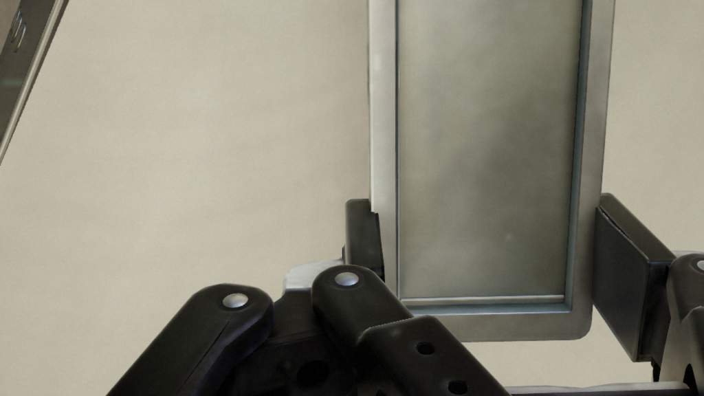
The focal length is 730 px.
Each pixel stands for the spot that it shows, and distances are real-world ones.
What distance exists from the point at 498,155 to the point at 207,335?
0.258ft

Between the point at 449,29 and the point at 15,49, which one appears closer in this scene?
the point at 449,29

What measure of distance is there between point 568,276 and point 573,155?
0.091 feet

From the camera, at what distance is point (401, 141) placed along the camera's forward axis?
0.157 m

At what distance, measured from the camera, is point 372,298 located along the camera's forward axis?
11.7cm

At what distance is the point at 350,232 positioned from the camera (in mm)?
148

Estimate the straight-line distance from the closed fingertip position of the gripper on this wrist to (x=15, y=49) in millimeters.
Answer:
180

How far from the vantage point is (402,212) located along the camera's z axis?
6.33 inches

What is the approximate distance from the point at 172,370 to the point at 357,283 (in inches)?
1.38

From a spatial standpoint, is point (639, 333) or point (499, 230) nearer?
point (639, 333)

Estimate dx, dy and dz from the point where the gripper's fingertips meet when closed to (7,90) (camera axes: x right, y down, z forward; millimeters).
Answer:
(-147, -45, 77)

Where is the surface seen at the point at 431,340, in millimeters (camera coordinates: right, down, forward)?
(11, 19, 97)

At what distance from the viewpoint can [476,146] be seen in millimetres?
157

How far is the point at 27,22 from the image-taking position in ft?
0.832

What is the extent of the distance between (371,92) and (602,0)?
5.0cm

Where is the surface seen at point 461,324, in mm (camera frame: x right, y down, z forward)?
(25, 29, 164)

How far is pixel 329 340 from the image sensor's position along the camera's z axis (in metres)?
0.120

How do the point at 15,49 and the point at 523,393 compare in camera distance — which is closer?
the point at 523,393

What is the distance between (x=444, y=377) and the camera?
0.089 metres

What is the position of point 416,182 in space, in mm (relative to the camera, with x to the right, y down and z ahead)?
(14, -3, 159)

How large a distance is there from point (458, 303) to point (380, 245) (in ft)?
0.110

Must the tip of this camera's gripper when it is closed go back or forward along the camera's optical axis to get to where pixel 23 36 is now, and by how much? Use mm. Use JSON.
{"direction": "forward", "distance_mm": 80}

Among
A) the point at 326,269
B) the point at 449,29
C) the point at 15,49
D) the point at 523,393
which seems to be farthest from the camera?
the point at 15,49

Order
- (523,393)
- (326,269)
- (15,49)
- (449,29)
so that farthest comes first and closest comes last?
(15,49), (449,29), (326,269), (523,393)

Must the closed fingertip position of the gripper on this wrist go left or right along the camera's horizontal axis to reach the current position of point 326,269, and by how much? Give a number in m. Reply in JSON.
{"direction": "left", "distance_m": 0.033}

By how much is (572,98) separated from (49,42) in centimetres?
16.6

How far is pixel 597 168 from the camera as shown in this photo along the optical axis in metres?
0.155
